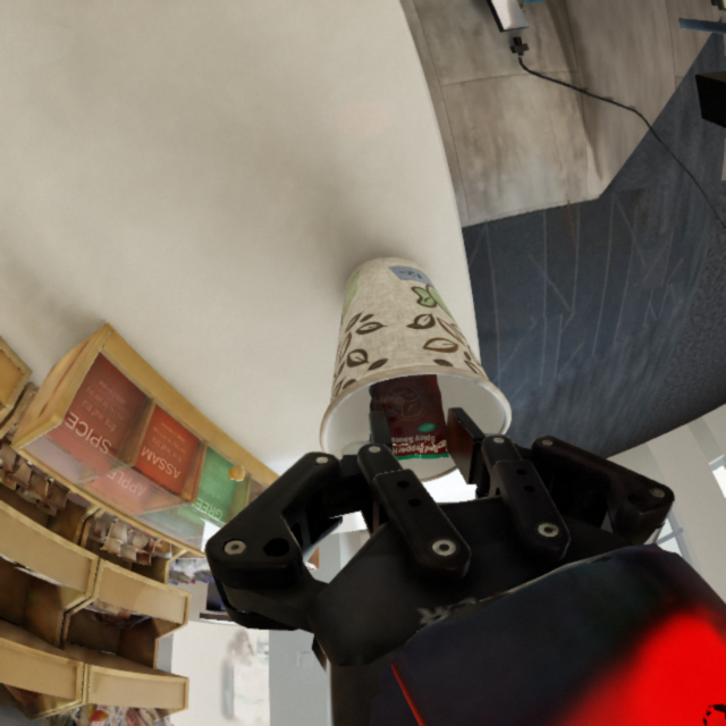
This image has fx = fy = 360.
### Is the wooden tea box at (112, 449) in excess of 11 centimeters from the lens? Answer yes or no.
Yes

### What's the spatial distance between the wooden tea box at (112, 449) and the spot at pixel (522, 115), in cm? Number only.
119.4

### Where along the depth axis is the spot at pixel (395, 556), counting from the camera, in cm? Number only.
7.5

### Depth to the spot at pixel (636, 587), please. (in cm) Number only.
2.9

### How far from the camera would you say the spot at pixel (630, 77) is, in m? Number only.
0.666

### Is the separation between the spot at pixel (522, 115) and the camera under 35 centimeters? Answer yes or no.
No

